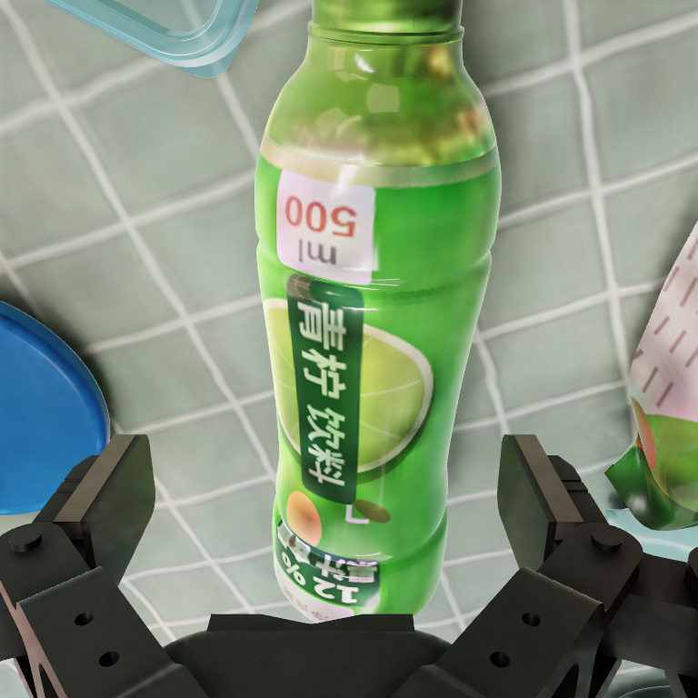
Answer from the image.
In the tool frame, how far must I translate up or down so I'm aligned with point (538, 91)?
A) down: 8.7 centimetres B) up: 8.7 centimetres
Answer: B
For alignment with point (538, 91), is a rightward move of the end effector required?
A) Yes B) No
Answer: A
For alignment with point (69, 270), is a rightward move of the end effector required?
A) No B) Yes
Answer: A
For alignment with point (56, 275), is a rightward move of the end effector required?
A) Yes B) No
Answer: B
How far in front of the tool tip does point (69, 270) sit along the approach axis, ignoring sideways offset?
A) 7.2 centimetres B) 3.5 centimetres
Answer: A
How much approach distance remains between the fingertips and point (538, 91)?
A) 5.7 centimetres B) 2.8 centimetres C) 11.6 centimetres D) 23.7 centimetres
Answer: A
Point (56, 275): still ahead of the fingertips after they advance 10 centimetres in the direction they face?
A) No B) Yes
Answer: A
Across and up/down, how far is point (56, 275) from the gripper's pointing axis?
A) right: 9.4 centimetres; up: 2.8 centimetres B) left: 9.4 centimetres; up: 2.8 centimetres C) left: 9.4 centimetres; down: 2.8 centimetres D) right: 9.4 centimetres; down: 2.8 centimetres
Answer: B
